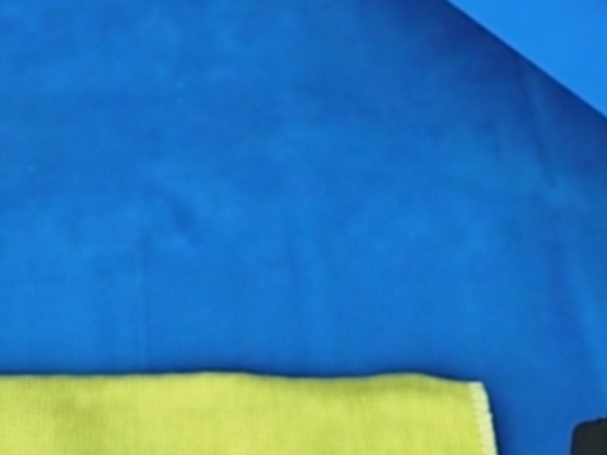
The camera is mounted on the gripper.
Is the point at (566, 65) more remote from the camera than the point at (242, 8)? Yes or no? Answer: No
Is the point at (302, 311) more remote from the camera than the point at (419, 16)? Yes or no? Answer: No
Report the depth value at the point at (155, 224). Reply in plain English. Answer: In this image, the depth of the point at (155, 224) is roughly 0.378 m.
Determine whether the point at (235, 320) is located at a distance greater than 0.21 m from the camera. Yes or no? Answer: Yes
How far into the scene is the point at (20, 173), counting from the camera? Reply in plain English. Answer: The point at (20, 173) appears at a camera distance of 0.378 m.
